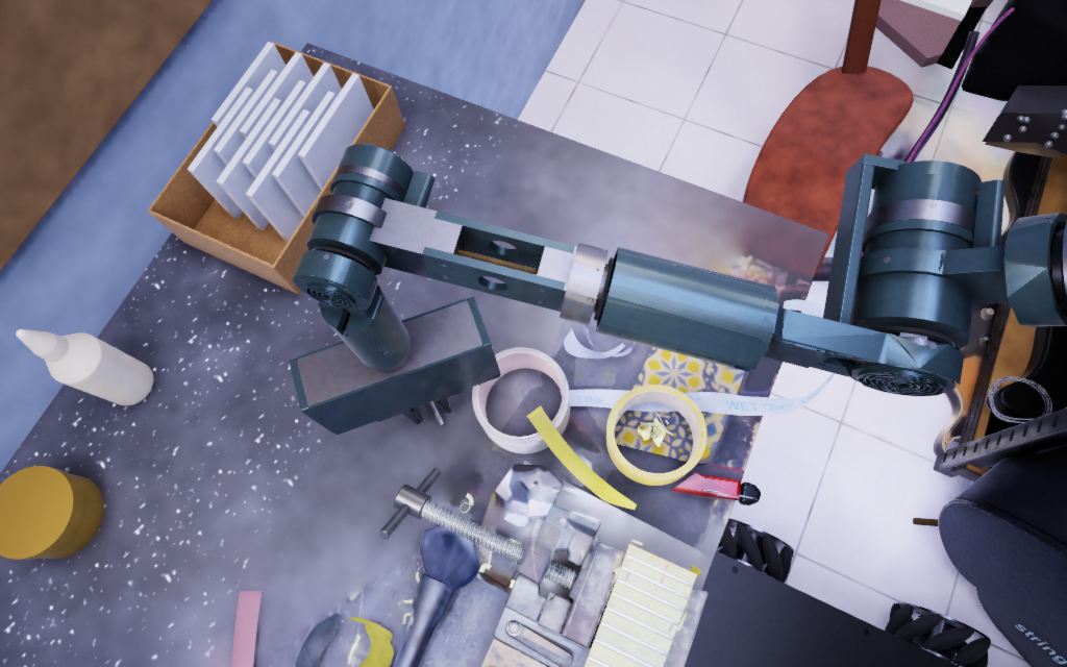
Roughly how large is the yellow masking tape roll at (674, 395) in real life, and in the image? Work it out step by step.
Actual size ~ 9.2 cm
Edges: (619, 469), (690, 398)
Size in the image = sqrt((690 - 619)**2 + (469 - 398)**2) = 100 px
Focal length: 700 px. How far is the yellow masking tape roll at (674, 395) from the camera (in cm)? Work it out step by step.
Depth = focal length * actual size / size in the image = 700 * 9.2 / 100 = 64.4 cm
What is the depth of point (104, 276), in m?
0.783
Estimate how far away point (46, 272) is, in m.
0.712
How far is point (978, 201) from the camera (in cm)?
40.8
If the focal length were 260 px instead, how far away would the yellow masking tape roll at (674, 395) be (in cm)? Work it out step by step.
Depth = focal length * actual size / size in the image = 260 * 9.2 / 100 = 23.9 cm
